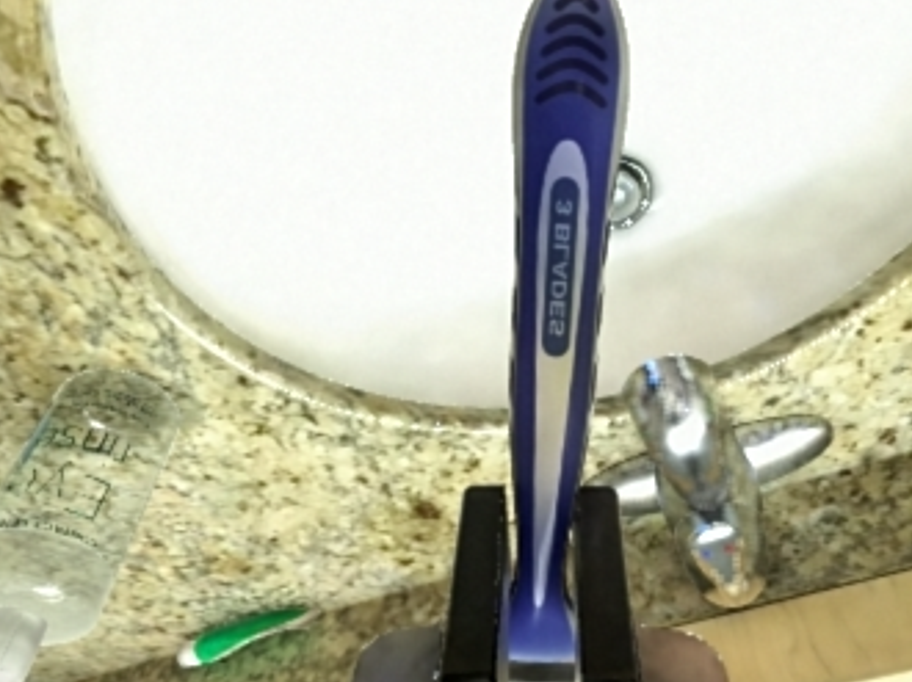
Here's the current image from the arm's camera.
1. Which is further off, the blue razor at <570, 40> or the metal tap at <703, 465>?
The metal tap.
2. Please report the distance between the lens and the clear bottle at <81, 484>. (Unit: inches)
12.4in.
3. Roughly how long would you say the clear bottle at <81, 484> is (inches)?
4.9in.
